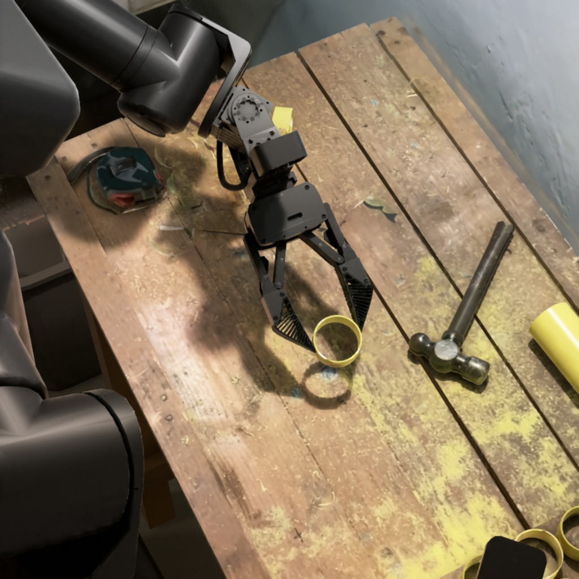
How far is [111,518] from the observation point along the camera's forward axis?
2.533 ft

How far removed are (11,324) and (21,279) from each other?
127.6 cm

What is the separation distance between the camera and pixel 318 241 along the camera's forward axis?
134.9cm

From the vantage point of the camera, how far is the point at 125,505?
2.533ft

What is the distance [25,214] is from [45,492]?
6.354ft

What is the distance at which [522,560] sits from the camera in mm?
995

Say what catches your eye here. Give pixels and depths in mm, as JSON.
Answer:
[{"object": "yellow ring", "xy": [329, 362], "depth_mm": 1337}, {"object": "ball peen hammer", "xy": [441, 362], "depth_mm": 1376}, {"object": "teal tape measure", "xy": [116, 176], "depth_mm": 1501}]

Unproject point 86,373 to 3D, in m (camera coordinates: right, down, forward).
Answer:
(-0.378, 0.156, 2.389)

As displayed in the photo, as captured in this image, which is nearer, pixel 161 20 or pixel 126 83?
pixel 126 83

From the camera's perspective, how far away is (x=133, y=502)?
77.4 cm

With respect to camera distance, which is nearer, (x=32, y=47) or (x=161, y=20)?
(x=32, y=47)

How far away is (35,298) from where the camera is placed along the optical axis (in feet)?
6.92

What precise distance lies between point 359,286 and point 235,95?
0.24 metres

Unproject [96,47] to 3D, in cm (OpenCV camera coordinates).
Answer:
(-19.5, -24.6, 130.2)

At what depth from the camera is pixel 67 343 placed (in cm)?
227.1

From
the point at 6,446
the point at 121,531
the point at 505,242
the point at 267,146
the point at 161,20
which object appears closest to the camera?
the point at 6,446

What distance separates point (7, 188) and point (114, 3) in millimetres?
1385

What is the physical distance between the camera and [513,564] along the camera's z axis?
3.265 ft
